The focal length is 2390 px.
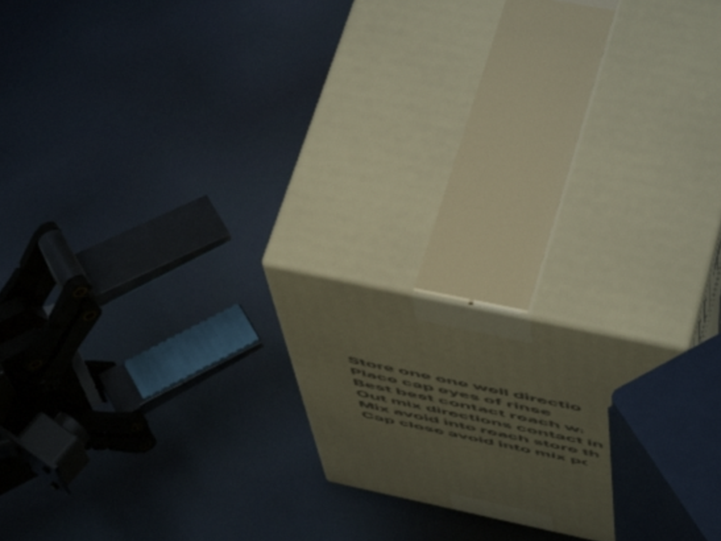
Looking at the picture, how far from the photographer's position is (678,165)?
3.254 ft

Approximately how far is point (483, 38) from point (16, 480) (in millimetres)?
287

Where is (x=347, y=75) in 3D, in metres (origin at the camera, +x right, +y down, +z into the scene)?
(-0.006, -0.084, 1.034)

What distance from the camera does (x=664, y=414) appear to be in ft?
1.98

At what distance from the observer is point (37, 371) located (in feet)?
3.35

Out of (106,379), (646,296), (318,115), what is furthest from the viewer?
(106,379)

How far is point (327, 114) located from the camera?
102.5 centimetres

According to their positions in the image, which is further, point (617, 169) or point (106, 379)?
point (106, 379)

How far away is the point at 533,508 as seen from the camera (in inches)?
44.56

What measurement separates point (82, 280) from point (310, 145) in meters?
0.12

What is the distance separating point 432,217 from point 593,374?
0.09 m

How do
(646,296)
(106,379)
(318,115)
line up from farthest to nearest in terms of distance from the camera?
(106,379) → (318,115) → (646,296)

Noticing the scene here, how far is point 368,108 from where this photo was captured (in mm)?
1024

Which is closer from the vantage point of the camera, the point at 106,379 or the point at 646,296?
the point at 646,296

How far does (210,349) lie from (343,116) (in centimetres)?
14.1

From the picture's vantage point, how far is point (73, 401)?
1058mm

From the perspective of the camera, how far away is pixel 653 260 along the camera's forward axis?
971 millimetres

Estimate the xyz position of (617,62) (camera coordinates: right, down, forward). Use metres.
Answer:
(0.110, -0.089, 1.021)

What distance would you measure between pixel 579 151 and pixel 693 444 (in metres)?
0.41

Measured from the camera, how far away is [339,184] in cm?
100.6

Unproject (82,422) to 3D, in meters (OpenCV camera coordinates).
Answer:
(-0.124, 0.068, 1.066)

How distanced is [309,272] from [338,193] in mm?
39
